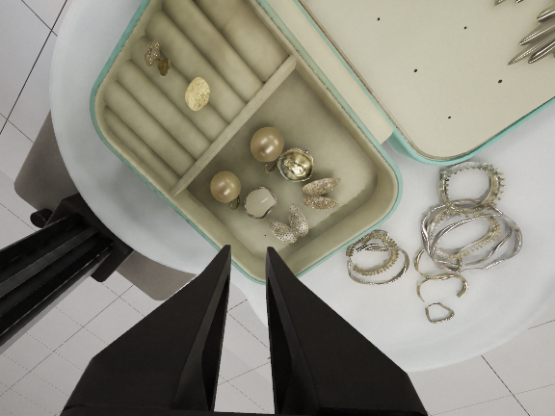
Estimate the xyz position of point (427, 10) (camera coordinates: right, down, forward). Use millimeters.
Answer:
(60, -82, 105)

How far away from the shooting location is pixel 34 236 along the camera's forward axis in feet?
0.960

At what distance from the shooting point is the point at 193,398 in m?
0.050

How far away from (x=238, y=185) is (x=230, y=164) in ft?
0.057

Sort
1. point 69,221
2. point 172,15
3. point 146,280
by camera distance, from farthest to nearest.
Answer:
point 146,280 > point 69,221 > point 172,15

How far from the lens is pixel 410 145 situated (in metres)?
0.127

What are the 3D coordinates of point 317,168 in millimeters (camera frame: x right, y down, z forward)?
(22, -25, 146)

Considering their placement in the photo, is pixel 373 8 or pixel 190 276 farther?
pixel 190 276

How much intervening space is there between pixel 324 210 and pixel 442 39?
0.314 ft

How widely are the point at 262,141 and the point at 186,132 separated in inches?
1.66

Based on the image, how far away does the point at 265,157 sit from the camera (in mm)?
126

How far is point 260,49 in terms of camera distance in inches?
4.25

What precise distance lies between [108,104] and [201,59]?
5.9 cm

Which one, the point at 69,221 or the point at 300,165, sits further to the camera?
the point at 69,221

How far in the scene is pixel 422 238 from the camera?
16.7 centimetres

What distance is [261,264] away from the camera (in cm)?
16.5

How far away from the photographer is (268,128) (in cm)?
12.5
